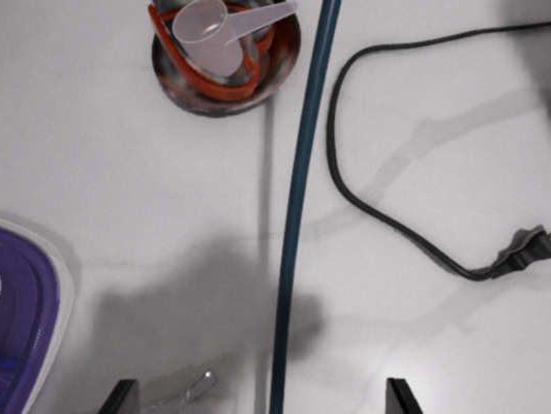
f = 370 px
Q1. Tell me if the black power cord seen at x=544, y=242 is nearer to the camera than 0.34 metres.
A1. Yes

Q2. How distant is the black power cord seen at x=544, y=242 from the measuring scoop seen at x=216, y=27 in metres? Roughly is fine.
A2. Approximately 0.32 metres

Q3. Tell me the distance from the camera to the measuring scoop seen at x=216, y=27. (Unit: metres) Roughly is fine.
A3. Approximately 0.33 metres

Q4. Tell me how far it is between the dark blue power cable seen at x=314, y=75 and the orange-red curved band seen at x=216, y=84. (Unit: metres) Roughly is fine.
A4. Approximately 0.15 metres

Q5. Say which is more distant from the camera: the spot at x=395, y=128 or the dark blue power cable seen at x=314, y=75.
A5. The spot at x=395, y=128

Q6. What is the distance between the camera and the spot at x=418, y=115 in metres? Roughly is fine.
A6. Approximately 0.32 metres

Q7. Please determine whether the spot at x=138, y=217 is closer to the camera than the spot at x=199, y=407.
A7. No

